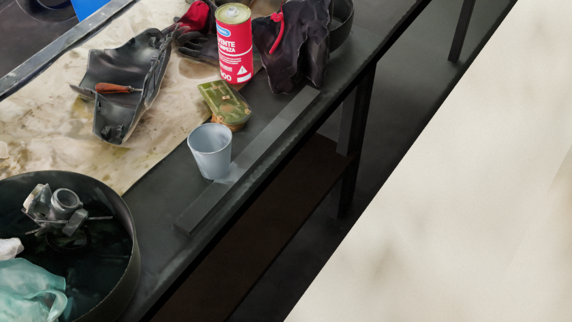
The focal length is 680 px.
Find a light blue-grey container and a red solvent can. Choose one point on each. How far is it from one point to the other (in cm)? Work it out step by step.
Light blue-grey container: pixel (210, 161), depth ≈ 145.8 cm
Red solvent can: pixel (236, 41), depth ≈ 163.0 cm
Difference in the image plane ≈ 29.0 cm
Depth difference = 163.0 − 145.8 = 17.2 cm
Total distance = √(difference in the image plane² + depth difference²) = √(29.0² + 17.2²) = 33.7 cm
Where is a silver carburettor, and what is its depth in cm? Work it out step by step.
Position in the image: (56, 205)
Opposite edges: (26, 198), (91, 240)
Size in pixels = √((91 − 26)² + (240 − 198)²) = 77 px
True size ≈ 14.9 cm
Distance from the camera = focal length × true size / size in pixels = 680 × 14.9 / 77 = 131.6 cm
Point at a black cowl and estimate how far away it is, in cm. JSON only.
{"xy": [113, 125], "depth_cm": 158.1}
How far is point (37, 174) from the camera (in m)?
1.392
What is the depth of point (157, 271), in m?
1.362
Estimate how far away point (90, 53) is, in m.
1.705
